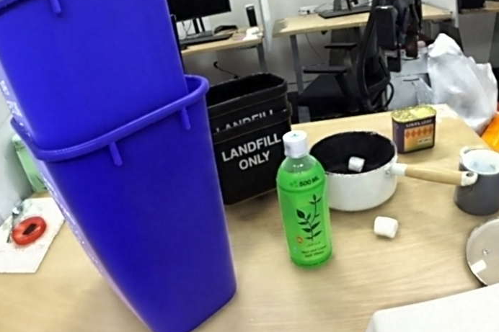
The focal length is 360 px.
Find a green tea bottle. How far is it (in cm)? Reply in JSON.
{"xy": [303, 204], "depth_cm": 45.0}
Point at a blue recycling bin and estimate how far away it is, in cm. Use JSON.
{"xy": [161, 205], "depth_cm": 35.0}
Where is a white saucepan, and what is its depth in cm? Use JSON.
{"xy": [376, 151], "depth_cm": 69.1}
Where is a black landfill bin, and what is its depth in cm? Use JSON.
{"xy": [271, 99], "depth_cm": 62.2}
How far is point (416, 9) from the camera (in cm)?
54.3
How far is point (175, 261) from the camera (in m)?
0.379
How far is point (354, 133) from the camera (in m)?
0.704
